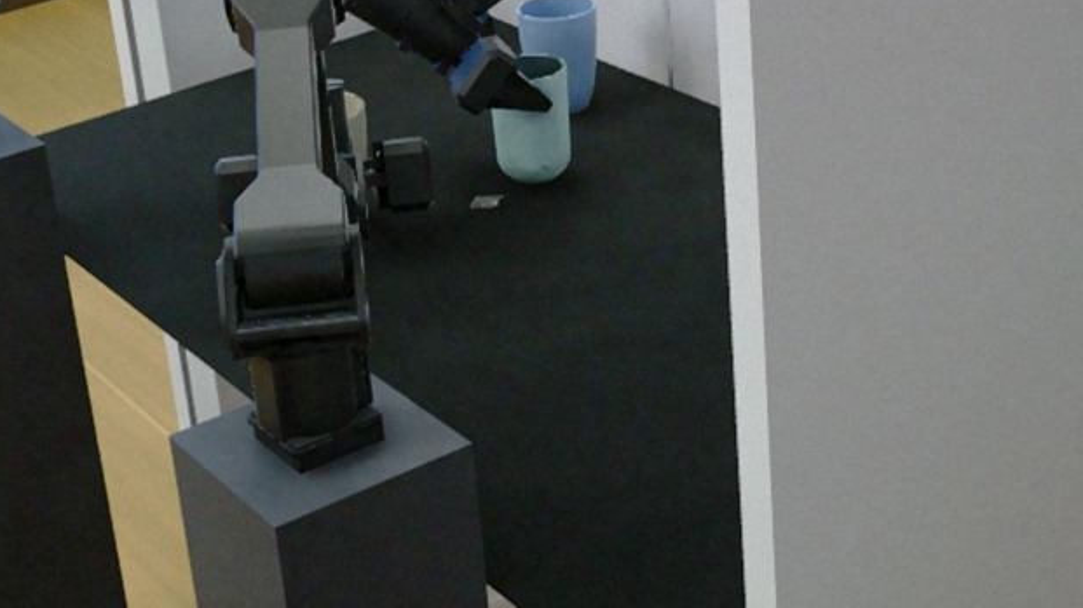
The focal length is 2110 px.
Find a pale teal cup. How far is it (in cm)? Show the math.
Position in the image: (517, 135)
Edge pixels: (493, 120), (568, 116)
Apparent size = √((568 − 493)² + (120 − 116)²) = 75 px
Actual size ≈ 6.8 cm
Depth = focal length × actual size / apparent size = 2110 × 6.8 / 75 = 191.3 cm
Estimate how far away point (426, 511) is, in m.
1.29
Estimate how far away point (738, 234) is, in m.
1.00
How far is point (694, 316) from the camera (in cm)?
168.0
